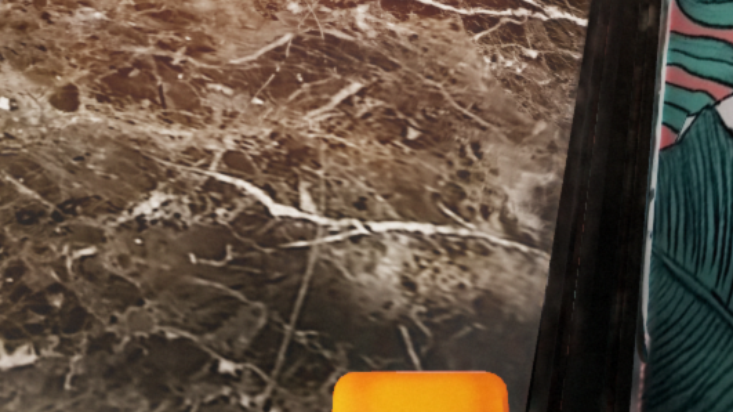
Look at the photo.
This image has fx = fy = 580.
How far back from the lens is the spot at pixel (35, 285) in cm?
30 centimetres.
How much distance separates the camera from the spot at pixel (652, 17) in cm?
46 centimetres.
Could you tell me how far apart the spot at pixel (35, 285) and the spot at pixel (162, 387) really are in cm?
8 centimetres.
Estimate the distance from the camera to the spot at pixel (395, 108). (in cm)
36 centimetres.
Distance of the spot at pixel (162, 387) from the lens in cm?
30 centimetres.
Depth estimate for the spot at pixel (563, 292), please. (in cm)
35 centimetres.
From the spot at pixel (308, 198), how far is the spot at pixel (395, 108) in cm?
8 centimetres.
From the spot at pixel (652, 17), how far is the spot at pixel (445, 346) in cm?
34 centimetres.
